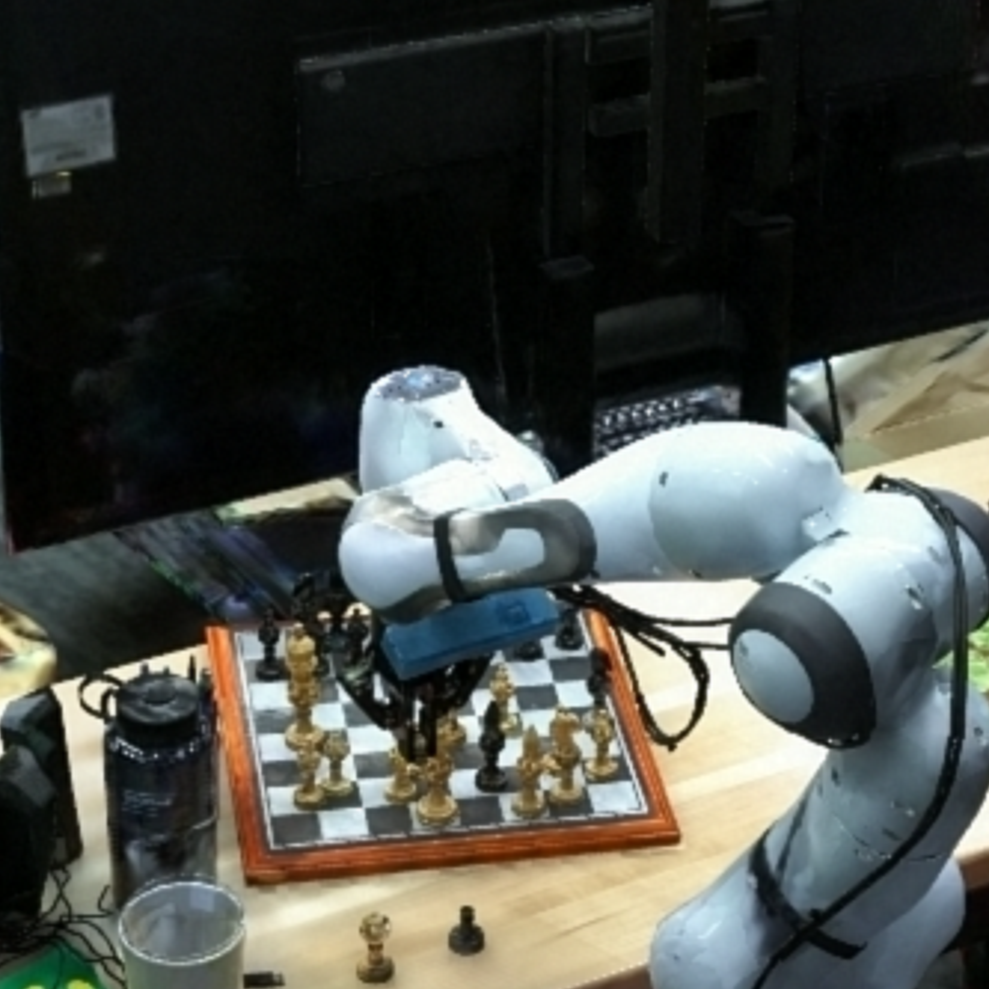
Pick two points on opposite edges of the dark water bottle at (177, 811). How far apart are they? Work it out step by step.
True size ≈ 8.9 cm
Opposite edges: (107, 813), (216, 811)
Apparent size = √((216 − 107)² + (813 − 811)²) = 109 px
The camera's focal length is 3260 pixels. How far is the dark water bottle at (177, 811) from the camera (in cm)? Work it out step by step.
Depth = focal length × true size / apparent size = 3260 × 8.9 / 109 = 266.2 cm
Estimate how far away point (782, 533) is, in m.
2.168
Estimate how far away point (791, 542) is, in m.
2.173
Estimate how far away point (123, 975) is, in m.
2.652
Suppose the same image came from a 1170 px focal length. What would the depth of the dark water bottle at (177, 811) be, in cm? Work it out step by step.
Depth = focal length × true size / apparent size = 1170 × 8.9 / 109 = 95.5 cm
